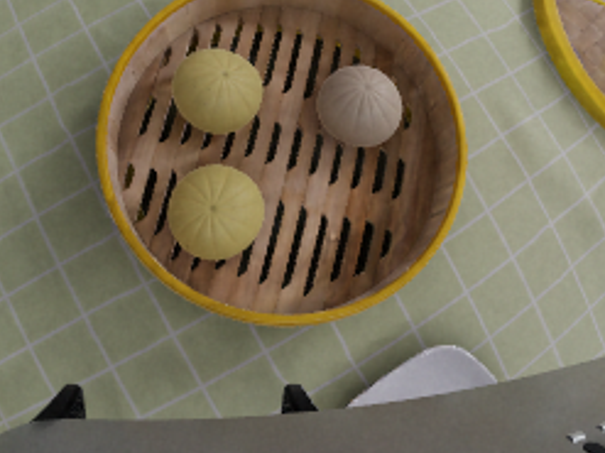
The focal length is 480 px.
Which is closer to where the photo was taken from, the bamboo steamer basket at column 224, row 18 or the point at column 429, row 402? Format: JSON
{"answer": "point at column 429, row 402"}
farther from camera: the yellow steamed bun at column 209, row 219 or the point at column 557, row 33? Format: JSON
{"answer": "point at column 557, row 33"}
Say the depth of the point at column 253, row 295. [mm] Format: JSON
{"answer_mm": 285}
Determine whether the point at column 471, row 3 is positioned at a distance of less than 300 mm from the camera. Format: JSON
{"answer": false}
